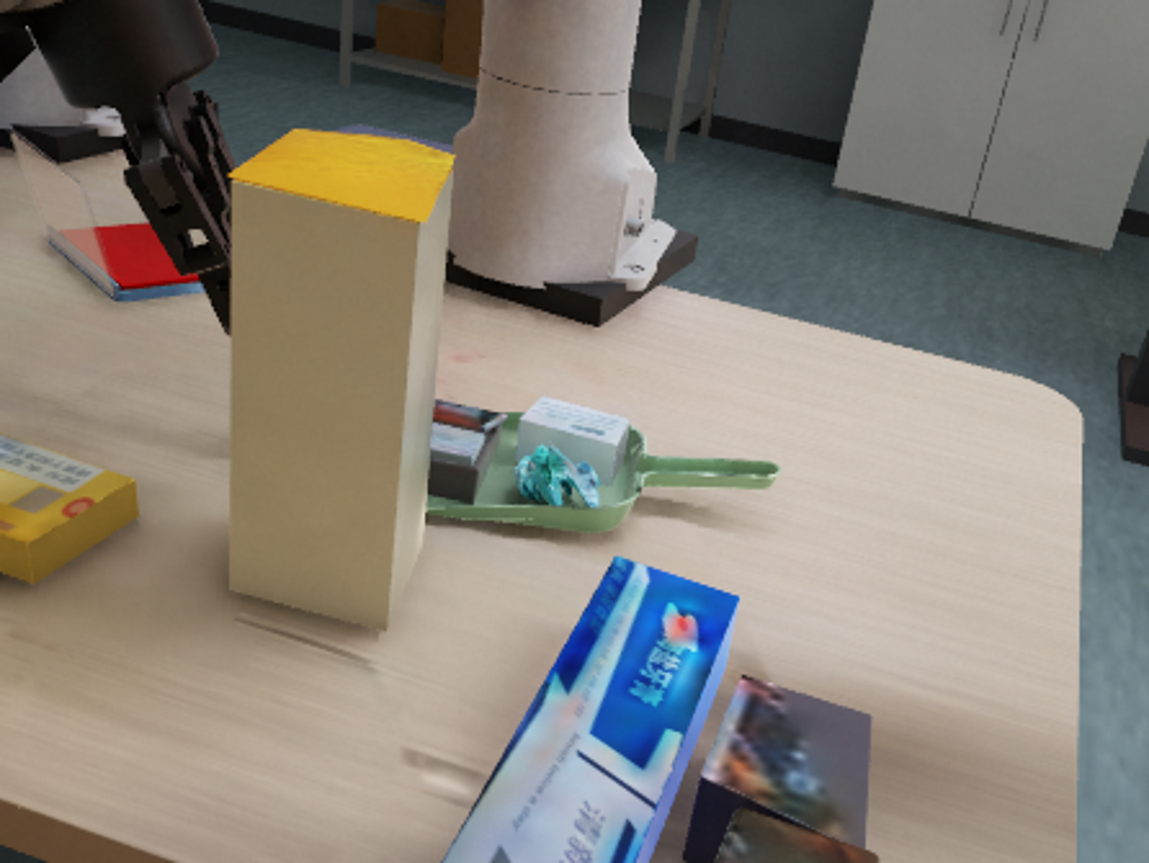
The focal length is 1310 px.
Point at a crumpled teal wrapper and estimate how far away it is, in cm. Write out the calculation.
Pixel: (539, 485)
Edges: (515, 471), (597, 477)
Apparent size = sqrt((597 - 515)^2 + (477 - 471)^2) = 82 px
Real size ≈ 4.5 cm
Depth = focal length * real size / apparent size = 1310 * 4.5 / 82 = 71.9 cm
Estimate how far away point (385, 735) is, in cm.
54.1
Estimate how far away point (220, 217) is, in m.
0.63
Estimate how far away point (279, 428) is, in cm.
56.2
